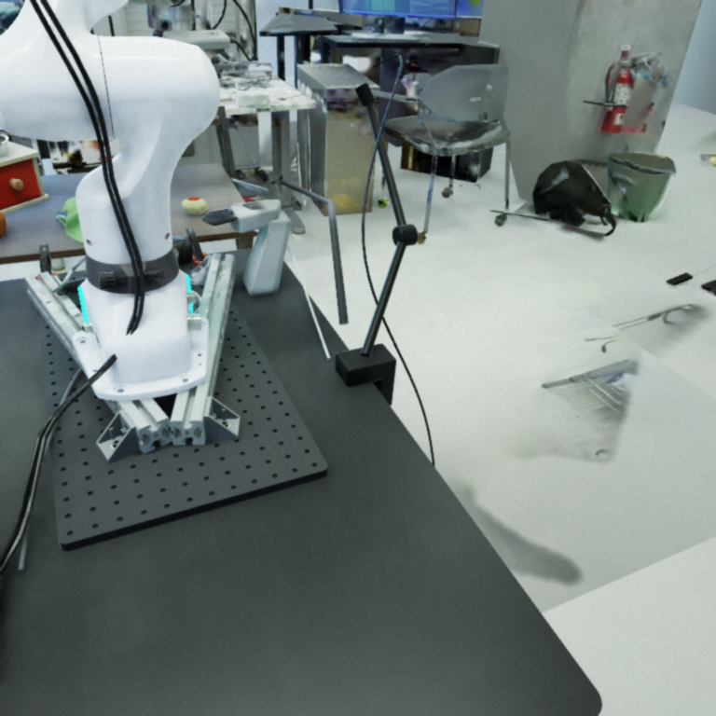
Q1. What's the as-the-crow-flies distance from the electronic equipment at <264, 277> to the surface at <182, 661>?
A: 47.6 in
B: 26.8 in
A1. B

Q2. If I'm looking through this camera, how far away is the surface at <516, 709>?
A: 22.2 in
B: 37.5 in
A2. A

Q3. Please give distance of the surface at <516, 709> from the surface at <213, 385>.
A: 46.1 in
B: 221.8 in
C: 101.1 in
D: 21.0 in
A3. D

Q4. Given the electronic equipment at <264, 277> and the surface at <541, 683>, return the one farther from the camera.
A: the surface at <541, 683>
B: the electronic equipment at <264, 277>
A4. B

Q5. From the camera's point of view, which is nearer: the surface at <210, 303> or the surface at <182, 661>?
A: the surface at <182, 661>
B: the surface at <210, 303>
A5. A

